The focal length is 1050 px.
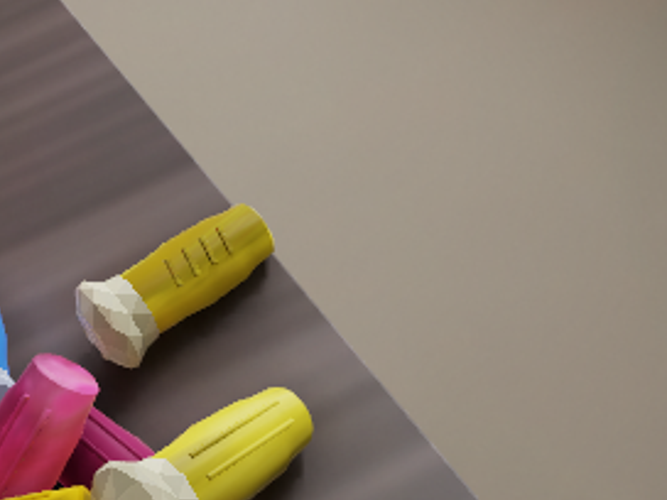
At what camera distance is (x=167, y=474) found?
220mm

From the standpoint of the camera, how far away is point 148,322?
0.897 feet

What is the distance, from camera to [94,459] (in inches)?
9.67

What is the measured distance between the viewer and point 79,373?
0.244m

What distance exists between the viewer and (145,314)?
27.3 centimetres

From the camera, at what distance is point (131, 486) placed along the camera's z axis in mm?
213

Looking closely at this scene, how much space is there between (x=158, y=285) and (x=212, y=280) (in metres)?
0.015

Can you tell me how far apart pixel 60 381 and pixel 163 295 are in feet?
0.157

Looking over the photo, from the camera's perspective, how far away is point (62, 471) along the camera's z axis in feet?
0.815

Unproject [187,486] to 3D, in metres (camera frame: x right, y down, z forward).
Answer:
(-0.031, 0.050, 0.221)

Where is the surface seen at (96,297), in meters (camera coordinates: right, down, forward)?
(-0.061, 0.012, 0.268)

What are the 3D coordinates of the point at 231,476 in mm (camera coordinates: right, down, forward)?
(-23, 50, 229)

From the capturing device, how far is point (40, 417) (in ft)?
0.765

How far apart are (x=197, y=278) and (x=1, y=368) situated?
2.23 inches

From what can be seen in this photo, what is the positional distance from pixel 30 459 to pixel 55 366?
22 mm

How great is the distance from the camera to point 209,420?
0.240 m
